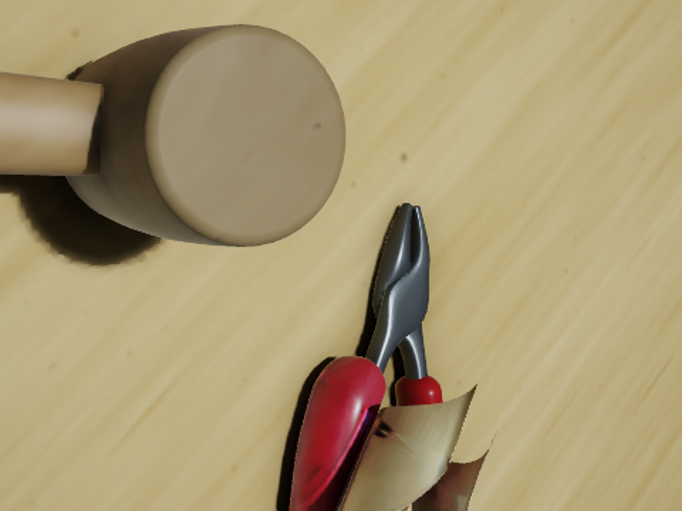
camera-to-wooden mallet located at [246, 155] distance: 26.5cm
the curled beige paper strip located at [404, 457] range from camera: 34.8cm
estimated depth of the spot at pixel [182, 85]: 25.5cm
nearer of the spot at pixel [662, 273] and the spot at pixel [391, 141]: the spot at pixel [391, 141]
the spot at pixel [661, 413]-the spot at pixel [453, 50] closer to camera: the spot at pixel [453, 50]
